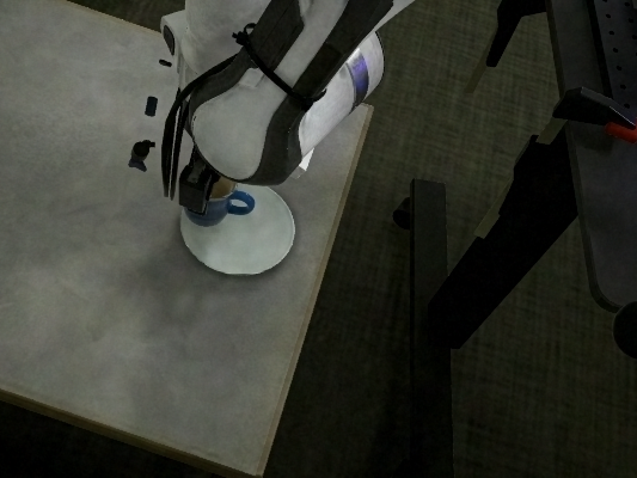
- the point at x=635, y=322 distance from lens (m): 0.48
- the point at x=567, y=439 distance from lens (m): 1.41
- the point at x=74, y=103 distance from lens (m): 1.02
